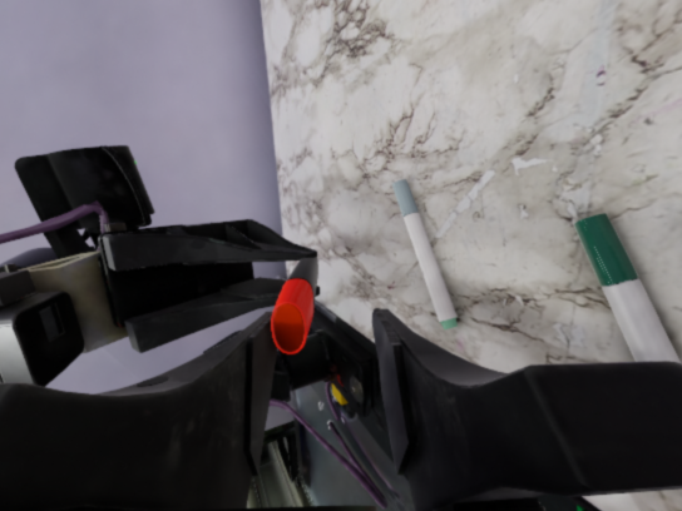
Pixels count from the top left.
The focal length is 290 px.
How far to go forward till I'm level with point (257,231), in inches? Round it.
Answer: 4 in
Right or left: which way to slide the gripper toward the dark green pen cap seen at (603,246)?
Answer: Right
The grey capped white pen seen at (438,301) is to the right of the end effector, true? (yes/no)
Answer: Yes
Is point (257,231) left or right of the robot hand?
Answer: Left
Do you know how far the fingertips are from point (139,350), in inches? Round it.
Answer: 5 in
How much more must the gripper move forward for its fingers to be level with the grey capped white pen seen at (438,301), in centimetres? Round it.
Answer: 4 cm
